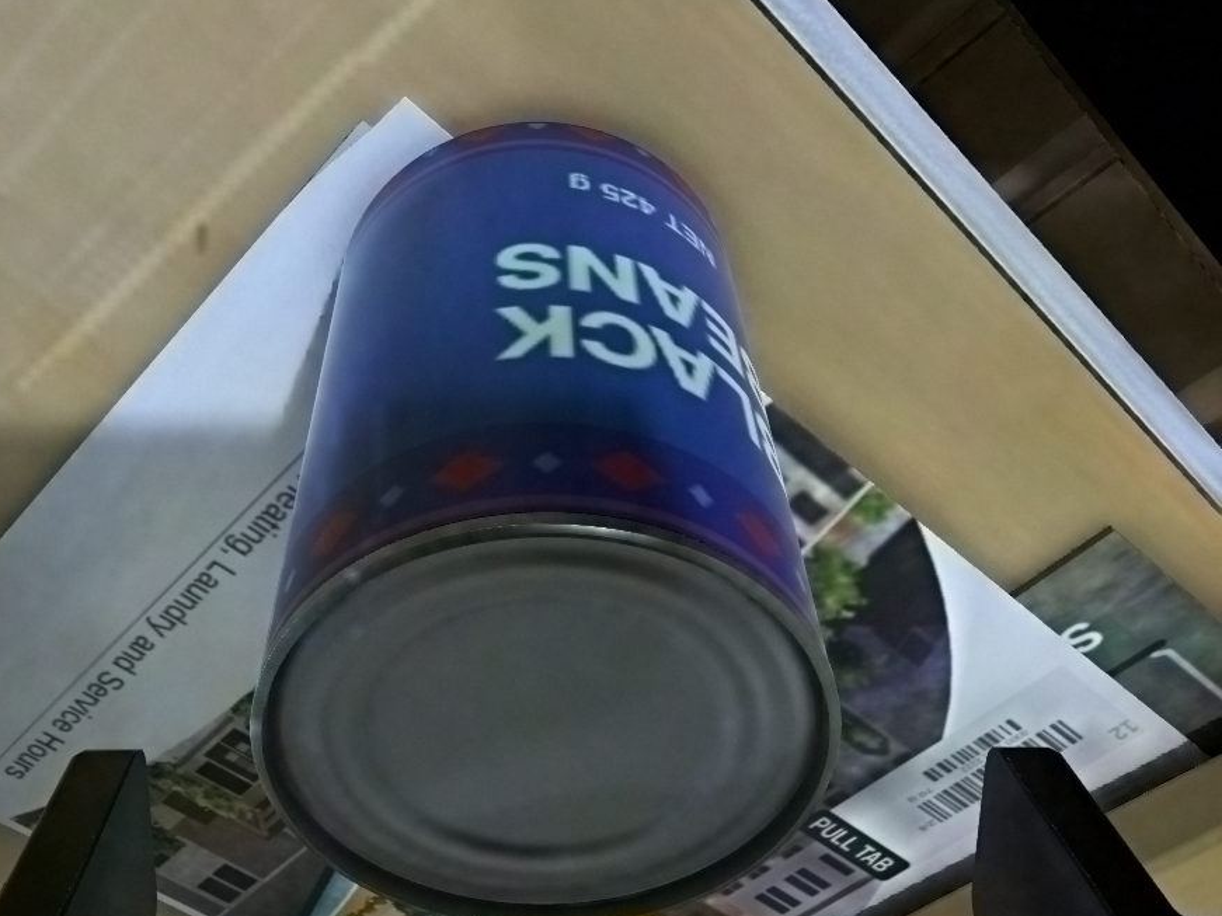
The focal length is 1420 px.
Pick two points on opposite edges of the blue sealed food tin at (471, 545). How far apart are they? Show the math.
Real size ≈ 6.8 cm
Opposite edges: (275, 596), (779, 468)
Size in pixels = √((779 − 275)² + (596 − 468)²) = 520 px
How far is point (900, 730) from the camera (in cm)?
33.7
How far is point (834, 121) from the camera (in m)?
0.250
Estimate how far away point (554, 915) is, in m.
0.200
